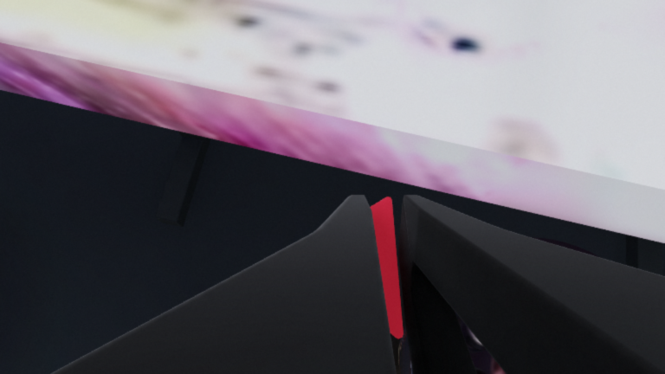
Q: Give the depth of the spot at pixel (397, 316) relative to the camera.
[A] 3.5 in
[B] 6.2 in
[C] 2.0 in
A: [A]
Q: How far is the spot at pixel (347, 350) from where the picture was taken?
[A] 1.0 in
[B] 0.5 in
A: [A]
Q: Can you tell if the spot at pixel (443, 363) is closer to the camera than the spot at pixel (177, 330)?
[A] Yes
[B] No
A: [B]
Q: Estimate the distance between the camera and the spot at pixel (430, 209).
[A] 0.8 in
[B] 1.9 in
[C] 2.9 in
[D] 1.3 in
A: [C]
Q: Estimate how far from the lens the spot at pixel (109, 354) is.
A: 1.0 in
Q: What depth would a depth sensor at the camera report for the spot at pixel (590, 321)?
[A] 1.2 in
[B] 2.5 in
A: [A]
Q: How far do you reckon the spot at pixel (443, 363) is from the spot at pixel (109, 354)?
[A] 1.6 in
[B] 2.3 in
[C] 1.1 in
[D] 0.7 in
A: [B]
